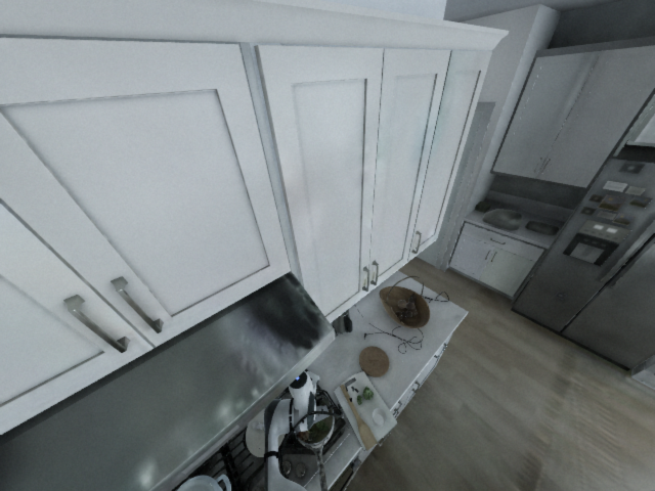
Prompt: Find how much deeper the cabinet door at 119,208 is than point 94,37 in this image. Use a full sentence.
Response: The camera's distance to the cabinet door at 119,208 is greater than its distance to point 94,37 by 8.1 cm.

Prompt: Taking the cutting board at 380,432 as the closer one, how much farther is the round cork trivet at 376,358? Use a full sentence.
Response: Seen from the camera, the round cork trivet at 376,358 lies further off than the cutting board at 380,432 by about 28.5 cm.

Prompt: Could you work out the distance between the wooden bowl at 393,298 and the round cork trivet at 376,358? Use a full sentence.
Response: The vector from the wooden bowl at 393,298 to the round cork trivet at 376,358 has a length of 51.6 cm.

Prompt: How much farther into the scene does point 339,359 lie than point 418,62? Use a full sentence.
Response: The depth of point 339,359 exceeds that of point 418,62 by 72.4 cm.

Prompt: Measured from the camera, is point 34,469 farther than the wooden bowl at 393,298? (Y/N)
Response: N

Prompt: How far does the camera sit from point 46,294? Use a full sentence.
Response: Seen from the camera, point 46,294 lies at a depth of 34.8 cm.

